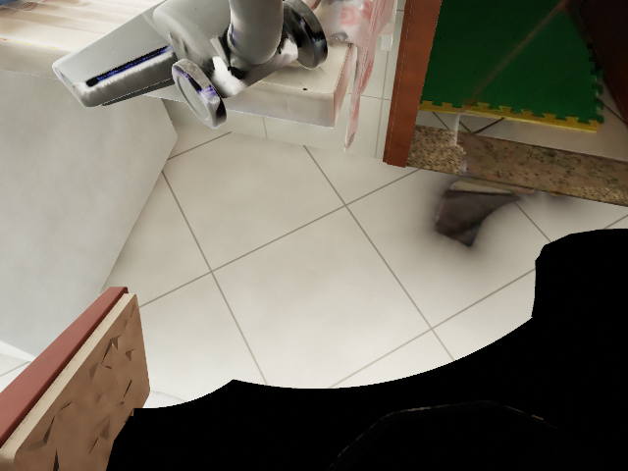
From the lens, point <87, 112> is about 104 cm away.
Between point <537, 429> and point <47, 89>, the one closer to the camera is point <537, 429>.
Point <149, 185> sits 136 cm from the camera.
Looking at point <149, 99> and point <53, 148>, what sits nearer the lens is point <53, 148>.
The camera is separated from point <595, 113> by 148 cm.
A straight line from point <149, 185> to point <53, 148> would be 40 cm long.
